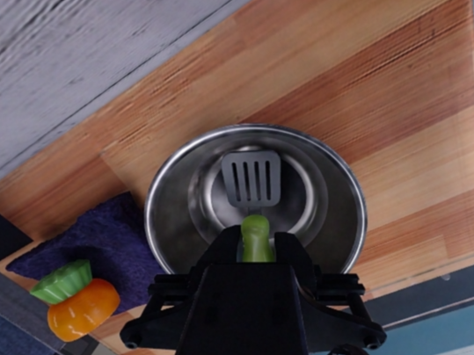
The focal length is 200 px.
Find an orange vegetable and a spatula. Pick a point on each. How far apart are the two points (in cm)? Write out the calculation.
Orange vegetable: pixel (99, 299), depth ≈ 13.9 cm
Spatula: pixel (254, 238), depth ≈ 11.8 cm
Gap in the image plane ≈ 11.9 cm
Depth gap = 13.9 - 11.8 = 2.1 cm
Straight-line distance = √(gap in the image plane² + depth gap²) = √(11.9² + 2.1²) = 12.1 cm
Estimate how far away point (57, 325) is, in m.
0.127
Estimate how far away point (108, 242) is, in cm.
14.2
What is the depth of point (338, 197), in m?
0.119
